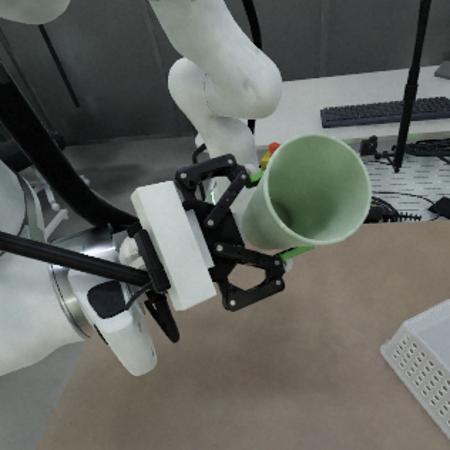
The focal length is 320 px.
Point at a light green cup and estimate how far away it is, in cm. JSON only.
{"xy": [314, 192], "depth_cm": 32.9}
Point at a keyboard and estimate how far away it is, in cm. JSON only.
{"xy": [379, 111], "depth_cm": 109.7}
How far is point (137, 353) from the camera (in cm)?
21.9
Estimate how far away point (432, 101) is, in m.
1.101
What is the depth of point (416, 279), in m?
0.509
